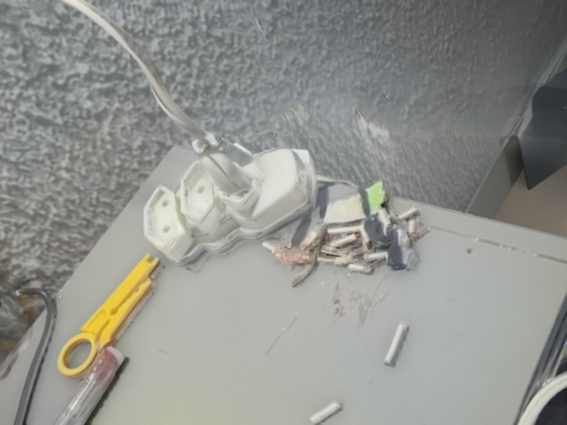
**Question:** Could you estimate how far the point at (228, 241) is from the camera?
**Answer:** 381 millimetres.

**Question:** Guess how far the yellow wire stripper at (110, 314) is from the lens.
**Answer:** 383 millimetres.

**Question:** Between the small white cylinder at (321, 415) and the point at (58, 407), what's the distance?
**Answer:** 165 millimetres.

